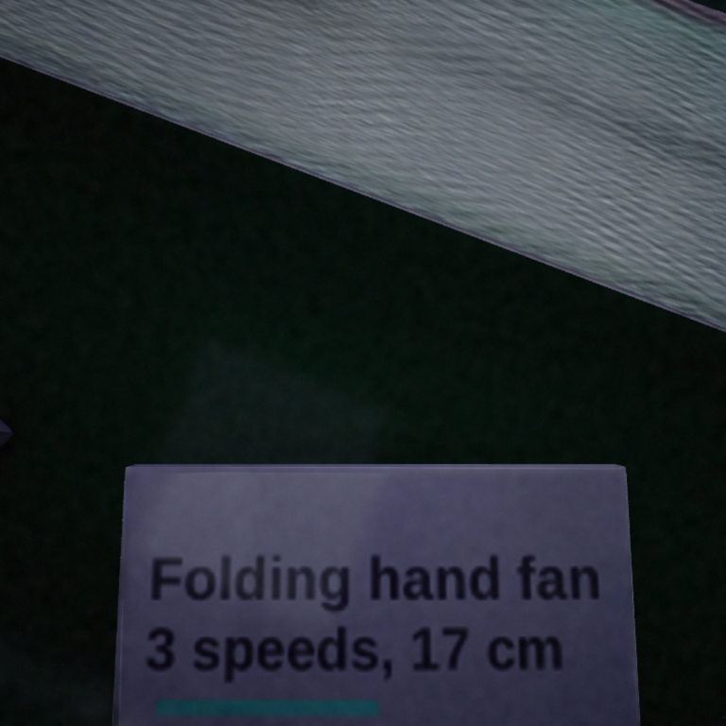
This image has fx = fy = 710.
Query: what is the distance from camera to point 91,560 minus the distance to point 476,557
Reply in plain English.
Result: It's 0.064 metres farther away.
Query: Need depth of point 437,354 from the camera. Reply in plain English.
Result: It's 0.183 metres away.
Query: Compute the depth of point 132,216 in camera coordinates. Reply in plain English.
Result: Close to 0.187 metres.
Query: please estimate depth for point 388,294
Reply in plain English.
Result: Depth: 0.185 metres.
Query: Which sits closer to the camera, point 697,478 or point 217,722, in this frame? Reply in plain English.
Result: The closer one is point 217,722.
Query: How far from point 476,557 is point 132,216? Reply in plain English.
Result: About 0.129 metres apart.
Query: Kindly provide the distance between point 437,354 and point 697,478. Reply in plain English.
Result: My estimate is 0.072 metres.
